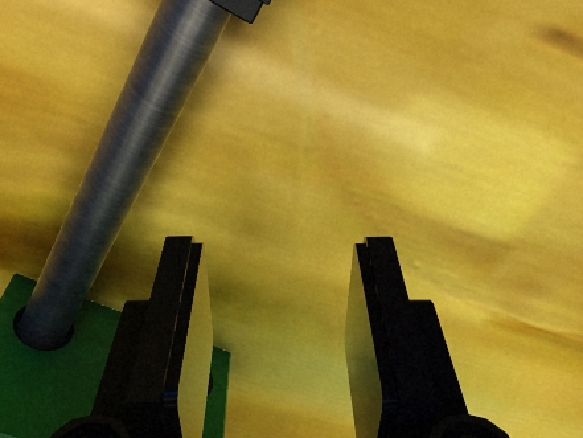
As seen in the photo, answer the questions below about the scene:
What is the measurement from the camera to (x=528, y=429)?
9.35 inches

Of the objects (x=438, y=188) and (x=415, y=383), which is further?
(x=438, y=188)

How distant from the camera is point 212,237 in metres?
0.17

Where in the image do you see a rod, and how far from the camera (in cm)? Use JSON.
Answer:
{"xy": [156, 69], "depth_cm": 11.9}

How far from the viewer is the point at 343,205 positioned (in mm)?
169

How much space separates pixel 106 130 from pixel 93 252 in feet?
0.11

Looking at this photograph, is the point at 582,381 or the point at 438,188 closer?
the point at 438,188

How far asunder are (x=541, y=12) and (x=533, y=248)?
0.07m

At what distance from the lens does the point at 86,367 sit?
169 millimetres

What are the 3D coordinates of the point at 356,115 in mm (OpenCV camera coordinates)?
(17, -27, 152)

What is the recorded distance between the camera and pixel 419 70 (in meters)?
0.14

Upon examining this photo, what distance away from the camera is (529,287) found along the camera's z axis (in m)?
0.19

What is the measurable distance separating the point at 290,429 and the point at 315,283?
81 mm

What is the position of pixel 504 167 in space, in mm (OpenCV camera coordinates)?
(60, -15, 162)

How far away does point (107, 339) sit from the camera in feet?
0.59

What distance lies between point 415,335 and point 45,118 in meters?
0.11

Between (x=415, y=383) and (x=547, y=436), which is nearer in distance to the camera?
(x=415, y=383)

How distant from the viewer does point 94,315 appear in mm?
184
